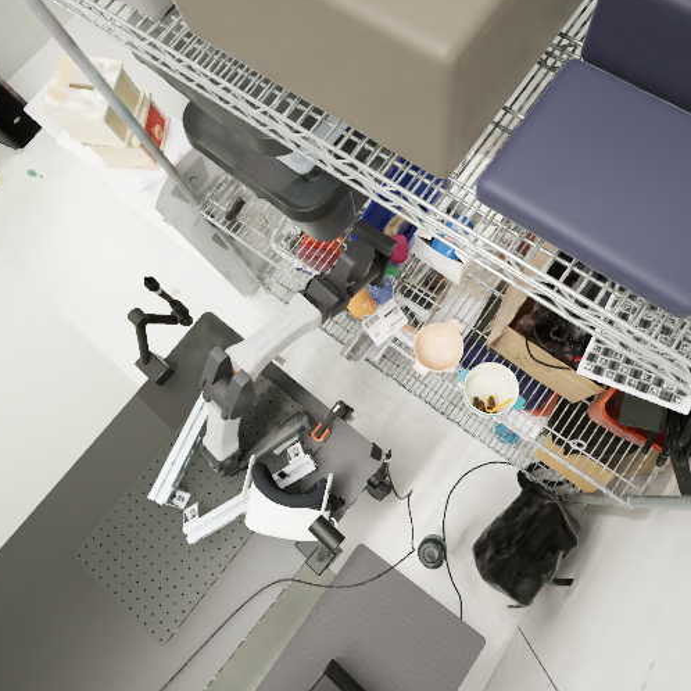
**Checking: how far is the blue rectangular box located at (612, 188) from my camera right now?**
0.54 meters

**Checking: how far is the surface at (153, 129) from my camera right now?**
1.53 meters

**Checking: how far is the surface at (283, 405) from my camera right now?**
1.40 meters

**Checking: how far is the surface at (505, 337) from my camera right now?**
1.27 meters

